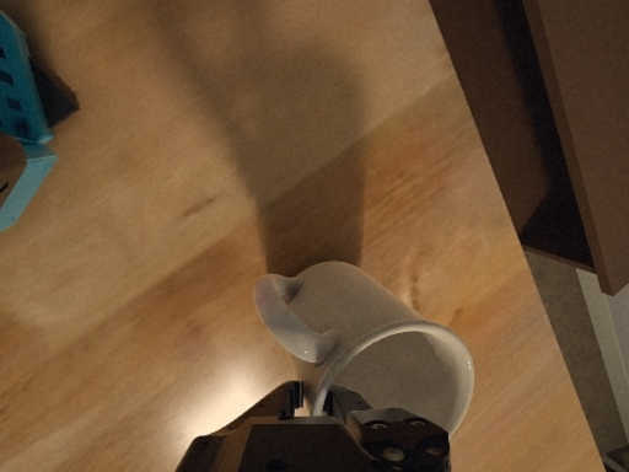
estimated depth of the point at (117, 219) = 20.0 centimetres
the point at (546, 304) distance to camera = 148.1 centimetres
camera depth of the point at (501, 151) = 107.5 centimetres
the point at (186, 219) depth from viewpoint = 21.2 centimetres
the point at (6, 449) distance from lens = 21.3 centimetres
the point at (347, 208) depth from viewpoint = 24.5 centimetres
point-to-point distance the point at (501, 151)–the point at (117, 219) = 113.6 centimetres
